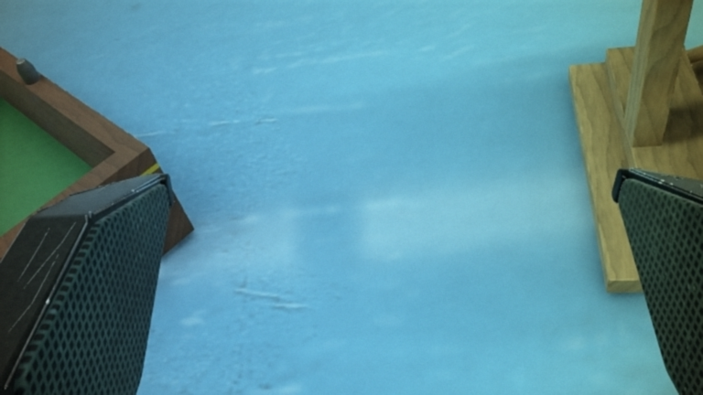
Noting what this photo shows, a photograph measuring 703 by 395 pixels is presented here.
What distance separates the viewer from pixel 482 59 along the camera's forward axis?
284 millimetres

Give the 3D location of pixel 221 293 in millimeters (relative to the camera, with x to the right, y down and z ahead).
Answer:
(-43, 32, 226)

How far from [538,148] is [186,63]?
17.2 centimetres

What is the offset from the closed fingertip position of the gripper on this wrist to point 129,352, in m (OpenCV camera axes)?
(-0.036, 0.023, -0.022)

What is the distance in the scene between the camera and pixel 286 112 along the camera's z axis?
283mm

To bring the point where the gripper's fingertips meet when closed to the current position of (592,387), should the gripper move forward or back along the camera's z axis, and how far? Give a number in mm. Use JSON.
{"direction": "forward", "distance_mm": 72}

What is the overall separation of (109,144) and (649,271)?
6.80 inches

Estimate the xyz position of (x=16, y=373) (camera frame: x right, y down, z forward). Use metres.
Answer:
(-0.030, 0.016, 0.061)

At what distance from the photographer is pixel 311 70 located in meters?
0.300

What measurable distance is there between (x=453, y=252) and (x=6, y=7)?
0.320 m

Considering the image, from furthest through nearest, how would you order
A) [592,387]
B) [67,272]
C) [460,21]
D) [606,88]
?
[460,21], [606,88], [592,387], [67,272]

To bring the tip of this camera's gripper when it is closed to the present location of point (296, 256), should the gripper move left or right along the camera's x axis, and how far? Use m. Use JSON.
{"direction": "left", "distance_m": 0.026}

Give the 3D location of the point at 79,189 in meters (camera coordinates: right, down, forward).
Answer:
(-0.083, -0.002, 0.206)

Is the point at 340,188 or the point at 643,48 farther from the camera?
the point at 340,188

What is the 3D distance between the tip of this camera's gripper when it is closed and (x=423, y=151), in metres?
0.146

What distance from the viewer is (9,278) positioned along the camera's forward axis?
0.069m

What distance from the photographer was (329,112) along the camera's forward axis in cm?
27.8

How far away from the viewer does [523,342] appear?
194mm

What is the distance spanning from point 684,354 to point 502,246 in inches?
5.08

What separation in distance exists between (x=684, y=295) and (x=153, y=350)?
6.67 inches

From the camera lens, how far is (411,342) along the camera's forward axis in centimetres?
20.1

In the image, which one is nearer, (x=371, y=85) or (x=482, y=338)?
(x=482, y=338)

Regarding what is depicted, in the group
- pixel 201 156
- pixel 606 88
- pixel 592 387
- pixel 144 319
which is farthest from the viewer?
pixel 201 156

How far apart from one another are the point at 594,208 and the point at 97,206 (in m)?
0.169

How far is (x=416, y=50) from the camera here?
296 mm

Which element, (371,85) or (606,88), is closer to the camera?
(606,88)

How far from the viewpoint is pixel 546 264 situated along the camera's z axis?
0.210 metres
